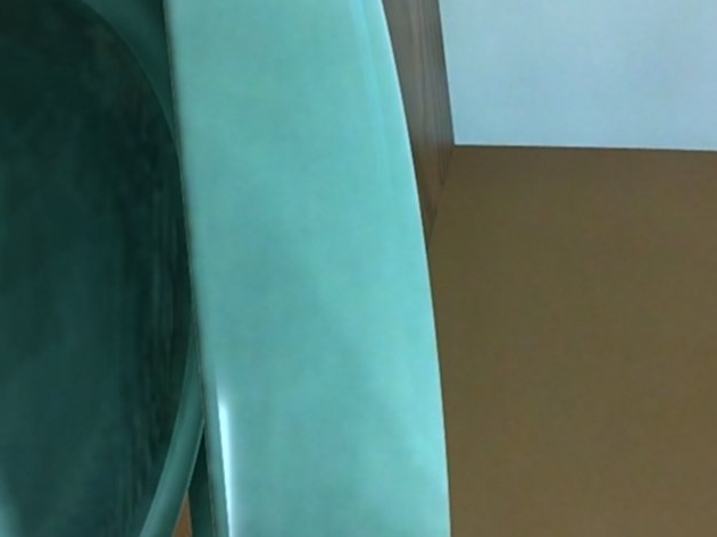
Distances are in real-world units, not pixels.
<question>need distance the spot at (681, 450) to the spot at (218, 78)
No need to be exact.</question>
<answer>0.43m</answer>
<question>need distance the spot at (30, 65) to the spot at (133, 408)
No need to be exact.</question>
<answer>0.07m</answer>
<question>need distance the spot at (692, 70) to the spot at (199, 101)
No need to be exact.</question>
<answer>0.50m</answer>
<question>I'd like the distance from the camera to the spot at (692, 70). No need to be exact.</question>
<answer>0.53m</answer>
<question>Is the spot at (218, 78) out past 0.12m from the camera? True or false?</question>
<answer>False</answer>
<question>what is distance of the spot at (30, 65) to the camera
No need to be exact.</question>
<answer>0.15m</answer>
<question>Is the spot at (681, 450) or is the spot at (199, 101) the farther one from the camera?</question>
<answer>The spot at (681, 450)</answer>
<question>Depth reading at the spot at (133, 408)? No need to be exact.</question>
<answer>0.20m</answer>
